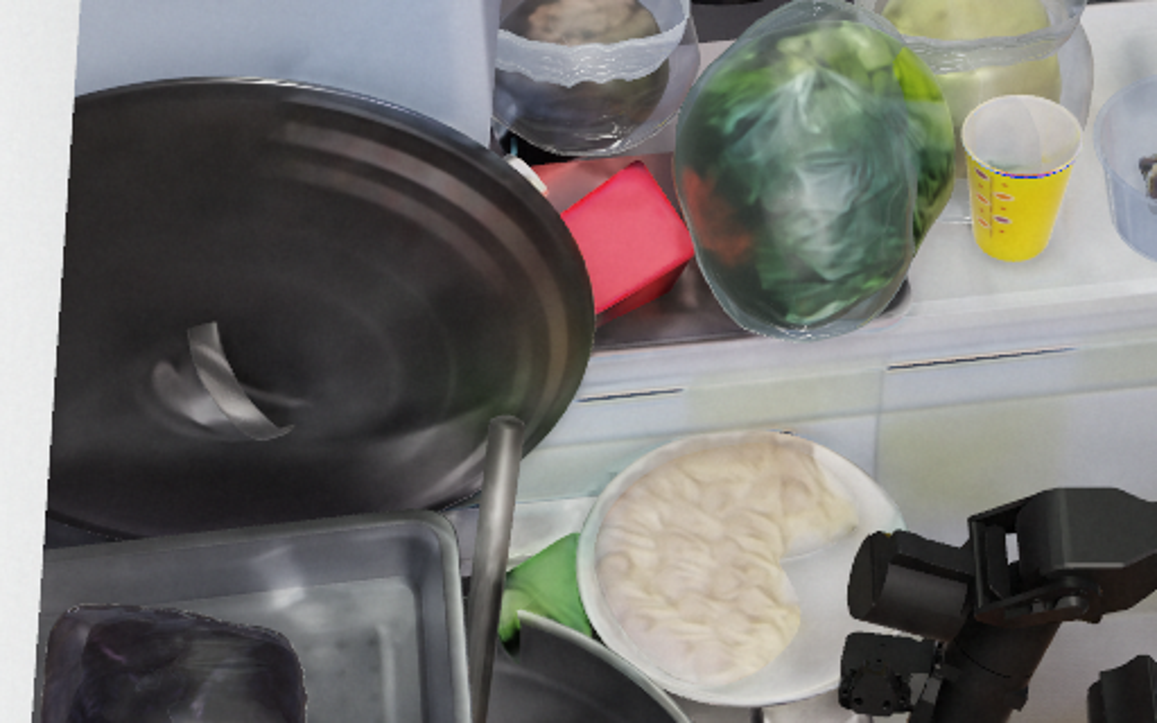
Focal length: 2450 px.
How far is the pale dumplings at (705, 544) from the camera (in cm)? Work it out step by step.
True size ≈ 16.1 cm
Opposite edges: (619, 496), (797, 597)
Size in the image = √((797 − 619)² + (597 − 496)²) = 205 px
Distance from the camera = focal length × true size / size in the image = 2450 × 16.1 / 205 = 192.4 cm
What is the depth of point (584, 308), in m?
1.741
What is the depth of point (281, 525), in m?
1.809
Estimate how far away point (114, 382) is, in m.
1.715
